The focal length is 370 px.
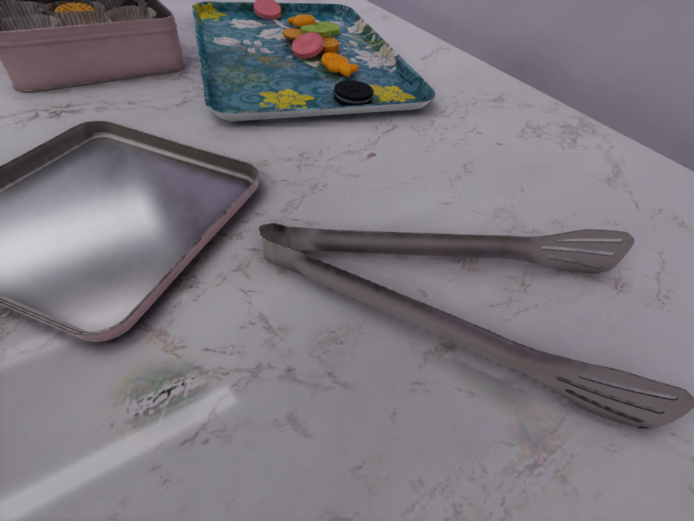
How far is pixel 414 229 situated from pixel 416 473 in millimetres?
181

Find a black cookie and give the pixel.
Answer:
(342, 91)

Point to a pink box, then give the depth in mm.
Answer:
(53,58), 393 mm

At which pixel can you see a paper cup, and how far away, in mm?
(50, 7), 484 mm

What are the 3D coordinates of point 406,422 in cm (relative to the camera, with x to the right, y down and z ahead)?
(3.2, 8.8, 20.2)

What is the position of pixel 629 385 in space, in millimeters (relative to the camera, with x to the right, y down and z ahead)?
(145, 64, 191)

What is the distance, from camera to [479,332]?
8.43 inches

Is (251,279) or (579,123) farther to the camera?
(579,123)

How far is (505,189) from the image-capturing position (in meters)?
0.358

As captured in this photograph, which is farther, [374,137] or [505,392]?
[374,137]

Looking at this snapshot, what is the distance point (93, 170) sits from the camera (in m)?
0.322

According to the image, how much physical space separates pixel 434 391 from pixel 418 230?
13.7cm

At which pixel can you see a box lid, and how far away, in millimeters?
(99, 186), 309 millimeters

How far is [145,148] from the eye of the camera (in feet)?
1.149

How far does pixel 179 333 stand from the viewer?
0.742 feet

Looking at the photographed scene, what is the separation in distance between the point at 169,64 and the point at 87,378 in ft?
1.320

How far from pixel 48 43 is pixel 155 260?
12.06 inches

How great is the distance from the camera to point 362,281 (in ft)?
0.769

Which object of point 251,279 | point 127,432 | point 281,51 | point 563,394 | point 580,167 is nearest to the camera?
point 127,432

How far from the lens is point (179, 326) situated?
0.229 m

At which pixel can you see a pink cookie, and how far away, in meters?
(305, 43), 0.519 meters

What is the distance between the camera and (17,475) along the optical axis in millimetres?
171

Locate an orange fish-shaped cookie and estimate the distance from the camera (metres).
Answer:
(330,60), 0.490 metres
